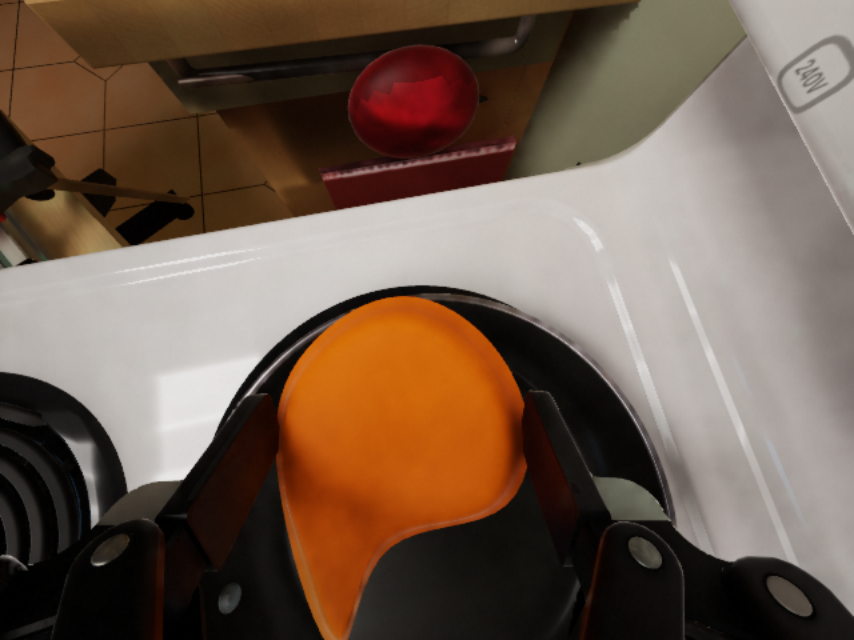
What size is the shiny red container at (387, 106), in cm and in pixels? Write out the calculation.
Real size ≈ 15.3 cm
Edge pixels: (348, 102), (479, 102)
Apparent size = 479 - 348 = 131 px
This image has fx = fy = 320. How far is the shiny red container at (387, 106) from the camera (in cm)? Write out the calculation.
Depth = focal length · real size / apparent size = 320 · 15.3 / 131 = 37.4 cm
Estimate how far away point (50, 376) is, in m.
0.18
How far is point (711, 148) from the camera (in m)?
0.17
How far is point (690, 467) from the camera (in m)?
0.18
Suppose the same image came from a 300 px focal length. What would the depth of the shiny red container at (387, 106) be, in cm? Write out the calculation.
Depth = focal length · real size / apparent size = 300 · 15.3 / 131 = 35.0 cm
